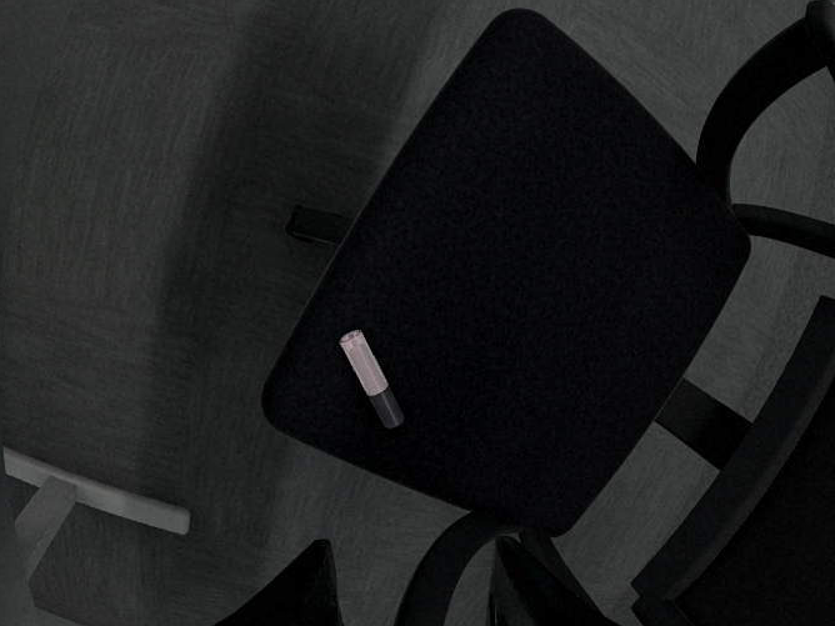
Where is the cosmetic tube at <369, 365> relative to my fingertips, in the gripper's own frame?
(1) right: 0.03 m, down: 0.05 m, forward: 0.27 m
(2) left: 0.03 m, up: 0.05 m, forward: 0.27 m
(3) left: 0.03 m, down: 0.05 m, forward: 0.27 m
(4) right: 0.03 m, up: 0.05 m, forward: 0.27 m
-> 3
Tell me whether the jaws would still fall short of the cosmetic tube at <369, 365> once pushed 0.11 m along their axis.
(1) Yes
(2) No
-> 1
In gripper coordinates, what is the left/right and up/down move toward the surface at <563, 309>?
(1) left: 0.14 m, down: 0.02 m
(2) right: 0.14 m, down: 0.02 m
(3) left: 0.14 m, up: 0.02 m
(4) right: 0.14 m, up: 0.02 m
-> 2
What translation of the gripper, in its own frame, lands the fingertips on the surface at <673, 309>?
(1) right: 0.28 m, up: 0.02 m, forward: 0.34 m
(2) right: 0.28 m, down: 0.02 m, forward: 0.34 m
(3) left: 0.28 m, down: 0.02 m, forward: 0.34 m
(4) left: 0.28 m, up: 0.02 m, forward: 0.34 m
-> 2
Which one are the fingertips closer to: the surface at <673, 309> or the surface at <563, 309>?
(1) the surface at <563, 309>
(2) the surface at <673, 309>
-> 1
